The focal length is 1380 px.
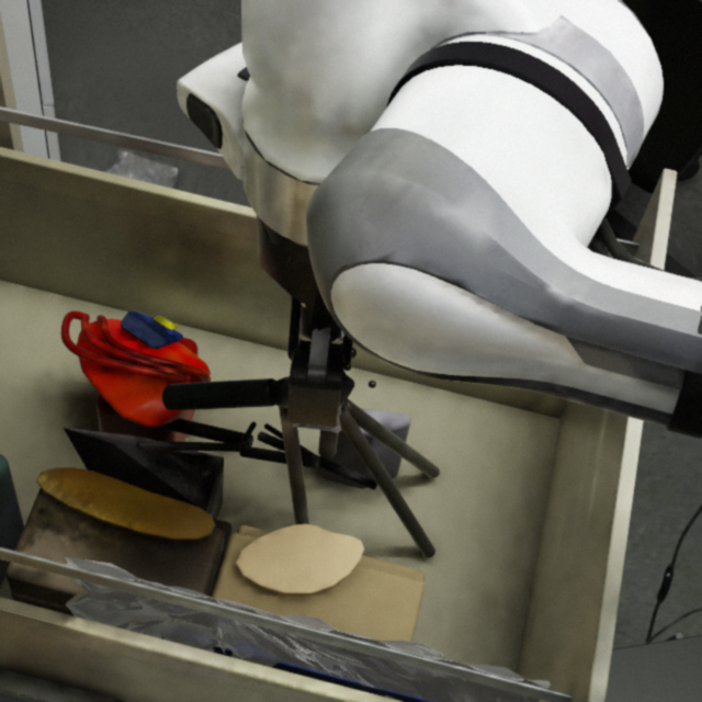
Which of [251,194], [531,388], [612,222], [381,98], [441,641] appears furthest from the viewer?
[612,222]

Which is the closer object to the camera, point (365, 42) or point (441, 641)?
point (365, 42)

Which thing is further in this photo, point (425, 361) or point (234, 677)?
point (234, 677)

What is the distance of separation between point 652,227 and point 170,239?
1.173 feet

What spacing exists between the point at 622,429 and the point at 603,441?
0.060 metres

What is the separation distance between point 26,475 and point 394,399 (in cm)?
28.5

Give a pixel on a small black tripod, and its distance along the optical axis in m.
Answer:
(188, 402), 0.853 m

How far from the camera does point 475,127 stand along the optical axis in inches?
19.74

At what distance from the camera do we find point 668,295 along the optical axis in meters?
0.482

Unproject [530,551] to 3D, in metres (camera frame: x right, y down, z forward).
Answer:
(0.133, 0.148, 1.020)

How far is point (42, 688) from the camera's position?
35.26 inches

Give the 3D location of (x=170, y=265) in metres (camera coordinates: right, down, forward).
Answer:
(-0.136, -0.064, 1.037)

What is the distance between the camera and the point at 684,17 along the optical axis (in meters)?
2.213

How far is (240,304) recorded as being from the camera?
1.057 m

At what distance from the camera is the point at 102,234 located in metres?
1.024

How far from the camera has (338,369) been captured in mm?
703

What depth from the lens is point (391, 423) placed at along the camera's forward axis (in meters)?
0.969

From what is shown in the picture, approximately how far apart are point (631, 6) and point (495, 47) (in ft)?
4.757
